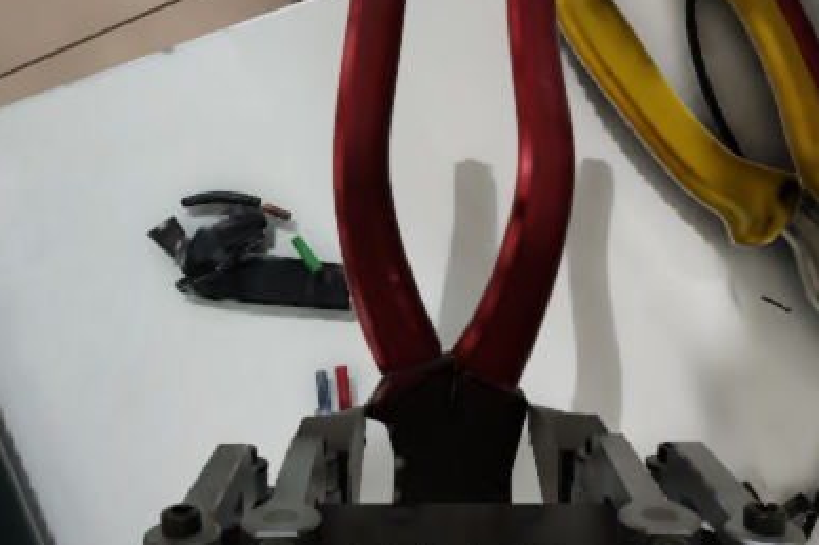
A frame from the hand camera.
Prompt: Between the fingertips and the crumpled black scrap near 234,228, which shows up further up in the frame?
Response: the crumpled black scrap near 234,228

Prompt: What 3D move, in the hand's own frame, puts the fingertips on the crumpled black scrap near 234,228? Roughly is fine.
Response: 7 centimetres to the left, 4 centimetres up, 6 centimetres forward

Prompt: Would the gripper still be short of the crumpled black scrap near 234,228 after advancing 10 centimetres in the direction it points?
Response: no

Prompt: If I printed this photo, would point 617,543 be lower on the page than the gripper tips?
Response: yes

